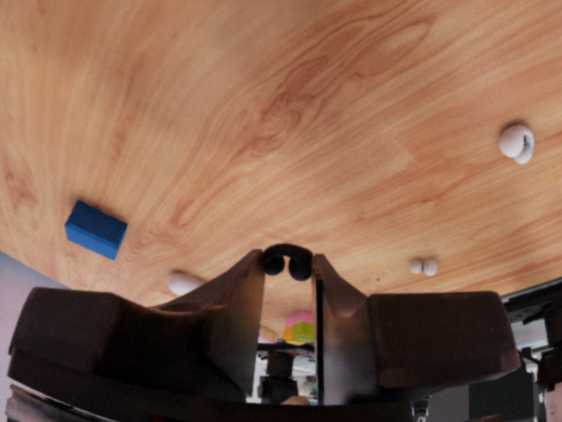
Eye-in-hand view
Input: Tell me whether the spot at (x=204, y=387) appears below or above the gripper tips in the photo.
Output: Below.
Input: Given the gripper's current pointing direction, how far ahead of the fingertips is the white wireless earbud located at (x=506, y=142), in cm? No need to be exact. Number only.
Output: 4
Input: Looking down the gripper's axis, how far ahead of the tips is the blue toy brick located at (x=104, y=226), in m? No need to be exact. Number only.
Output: 0.08
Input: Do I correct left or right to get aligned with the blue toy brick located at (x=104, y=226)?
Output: left
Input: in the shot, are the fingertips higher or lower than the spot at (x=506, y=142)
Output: Lower.
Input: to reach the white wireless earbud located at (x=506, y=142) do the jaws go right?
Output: Yes.
